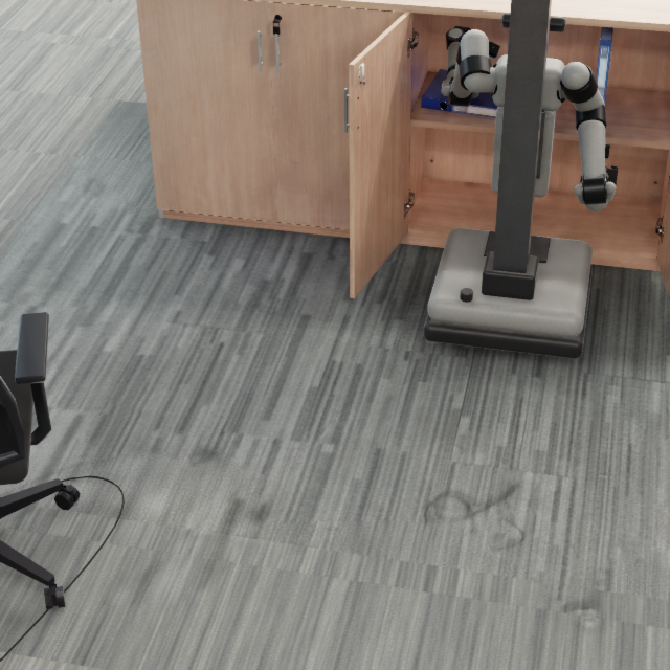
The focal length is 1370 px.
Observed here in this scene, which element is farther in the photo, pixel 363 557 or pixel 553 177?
pixel 553 177

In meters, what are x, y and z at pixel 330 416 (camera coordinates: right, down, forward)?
(-0.014, 0.239, 4.024)

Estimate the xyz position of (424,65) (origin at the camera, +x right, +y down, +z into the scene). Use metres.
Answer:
(0.310, -0.934, 4.735)

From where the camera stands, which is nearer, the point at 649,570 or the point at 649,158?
the point at 649,570

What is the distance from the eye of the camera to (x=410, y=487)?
3.770 meters

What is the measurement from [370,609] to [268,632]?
261mm

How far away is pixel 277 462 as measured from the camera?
3.860 m

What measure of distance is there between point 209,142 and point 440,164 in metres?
0.881

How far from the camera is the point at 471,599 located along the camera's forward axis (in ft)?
11.254

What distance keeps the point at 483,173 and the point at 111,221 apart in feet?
4.476

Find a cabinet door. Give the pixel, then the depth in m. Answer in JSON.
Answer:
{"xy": [371, 215], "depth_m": 4.385}

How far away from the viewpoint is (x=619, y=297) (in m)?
4.509

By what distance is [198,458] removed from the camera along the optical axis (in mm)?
3878

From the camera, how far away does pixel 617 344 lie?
4.297 m

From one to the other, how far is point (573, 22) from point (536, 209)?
0.869 meters

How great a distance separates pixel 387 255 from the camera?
4.627m

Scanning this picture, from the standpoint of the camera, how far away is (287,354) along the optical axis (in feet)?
14.021

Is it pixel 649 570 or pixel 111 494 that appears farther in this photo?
pixel 111 494
